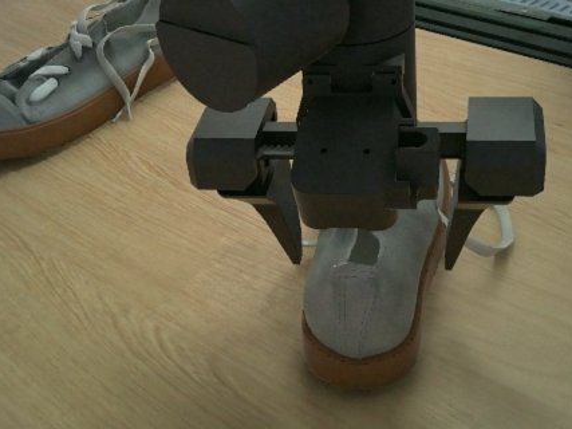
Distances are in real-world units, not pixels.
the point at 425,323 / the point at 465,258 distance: 7.0 centimetres
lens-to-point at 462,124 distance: 45.8 centimetres
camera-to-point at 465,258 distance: 56.9 centimetres
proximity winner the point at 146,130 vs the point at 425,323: the point at 425,323
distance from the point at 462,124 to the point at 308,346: 14.7 centimetres
